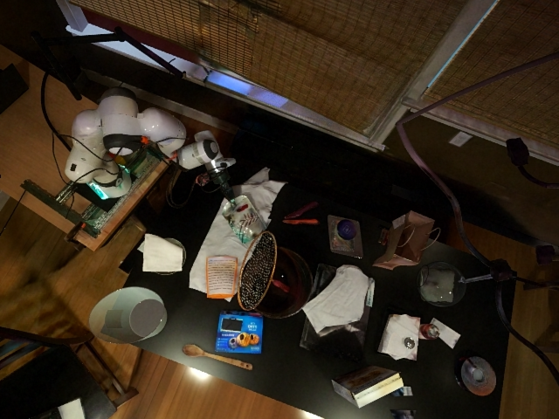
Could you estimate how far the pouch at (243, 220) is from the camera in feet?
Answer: 5.5
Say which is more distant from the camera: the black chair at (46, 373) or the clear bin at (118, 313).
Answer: black chair
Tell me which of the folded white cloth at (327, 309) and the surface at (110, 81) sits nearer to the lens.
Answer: folded white cloth at (327, 309)
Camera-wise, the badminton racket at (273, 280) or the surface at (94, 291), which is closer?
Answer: badminton racket at (273, 280)
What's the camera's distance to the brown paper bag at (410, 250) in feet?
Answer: 5.5
